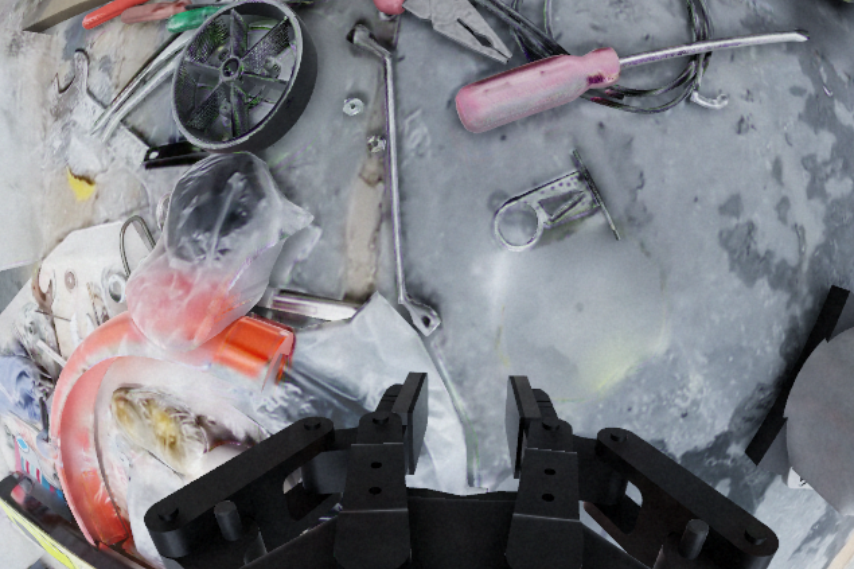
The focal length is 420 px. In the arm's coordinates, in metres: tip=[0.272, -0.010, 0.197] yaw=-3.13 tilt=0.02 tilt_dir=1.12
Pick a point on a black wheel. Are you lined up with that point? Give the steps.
Black wheel: pixel (221, 112)
Where the gripper would land: (473, 310)
Error right in the picture ≈ -0.176 m
Error up in the picture ≈ 0.144 m
Picture right, in the arm's axes = (cos(yaw), sin(yaw)) = (cos(-3.13), sin(-3.13)) = (-1.000, -0.012)
Picture up, in the arm's axes = (-sin(yaw), cos(yaw)) = (0.012, -1.000)
Move = error right × picture right + error up × picture up = -0.176 × (-1.000, -0.012) + 0.144 × (0.012, -1.000) = (0.178, -0.142) m
New position = tip + move = (0.272, -0.010) + (0.178, -0.142) = (0.450, -0.152) m
Length of the move = √(0.178² + (-0.142)²) = 0.228 m
Lined up (within 0.02 m)? 0.228 ≥ 0.02, so no
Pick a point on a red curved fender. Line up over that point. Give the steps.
Red curved fender: pixel (231, 354)
Where the gripper would land: (473, 310)
Error right in the picture ≈ -0.142 m
Error up in the picture ≈ -0.011 m
Picture right, in the arm's axes = (cos(yaw), sin(yaw)) = (cos(-3.13), sin(-3.13)) = (-1.000, -0.012)
Picture up, in the arm's axes = (-sin(yaw), cos(yaw)) = (0.012, -1.000)
Move = error right × picture right + error up × picture up = -0.142 × (-1.000, -0.012) + (-0.011) × (0.012, -1.000) = (0.142, 0.013) m
New position = tip + move = (0.272, -0.010) + (0.142, 0.013) = (0.414, 0.003) m
Length of the move = √(0.142² + 0.013²) = 0.143 m
Lined up before the move (within 0.02 m)? 0.143 ≥ 0.02, so no
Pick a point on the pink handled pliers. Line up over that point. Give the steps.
Pink handled pliers: pixel (437, 12)
Where the gripper would land: (473, 310)
Error right in the picture ≈ -0.029 m
Error up in the picture ≈ 0.203 m
Picture right, in the arm's axes = (cos(yaw), sin(yaw)) = (cos(-3.13), sin(-3.13)) = (-1.000, -0.012)
Picture up, in the arm's axes = (-sin(yaw), cos(yaw)) = (0.012, -1.000)
Move = error right × picture right + error up × picture up = -0.029 × (-1.000, -0.012) + 0.203 × (0.012, -1.000) = (0.031, -0.203) m
New position = tip + move = (0.272, -0.010) + (0.031, -0.203) = (0.303, -0.213) m
Length of the move = √(0.031² + (-0.203)²) = 0.205 m
Lined up before the move (within 0.02 m)? 0.205 ≥ 0.02, so no
